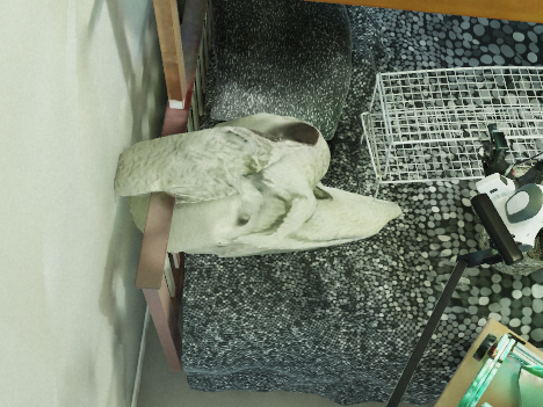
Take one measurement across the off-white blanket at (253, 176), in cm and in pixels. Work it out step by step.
True size ~ 42.4 cm
Edges: (244, 117), (266, 253)
Size in pixels = sqrt((266 - 244)**2 + (253 - 117)**2) = 138 px
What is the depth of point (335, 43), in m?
2.343
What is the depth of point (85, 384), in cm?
190.0
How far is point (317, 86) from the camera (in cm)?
226.2
